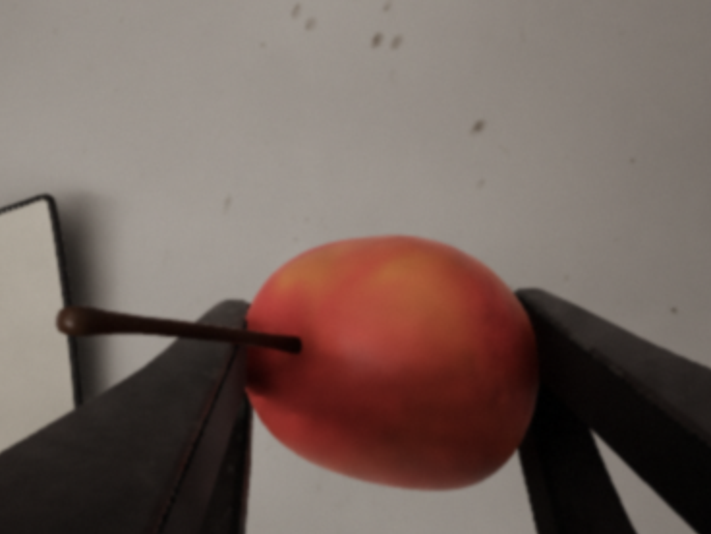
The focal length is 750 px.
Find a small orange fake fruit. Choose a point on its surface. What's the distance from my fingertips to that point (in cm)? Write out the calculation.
Where the fingertips would meet: at (378, 326), depth ≈ 11.6 cm
Small orange fake fruit: at (356, 397), depth ≈ 8.5 cm
Ahead = object depth − fingertip depth = 8.5 − 11.6 = -3.1 cm
Right of the fingertips ≈ -0.6 cm
Down from the fingertips ≈ 0.3 cm
Total distance = √(ahead² + right² + down²) = √((-3.1)² + (-0.6)² + 0.3²) = 3.2 cm
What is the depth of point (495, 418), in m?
0.09
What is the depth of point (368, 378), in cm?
8.4
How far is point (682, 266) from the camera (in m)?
0.34
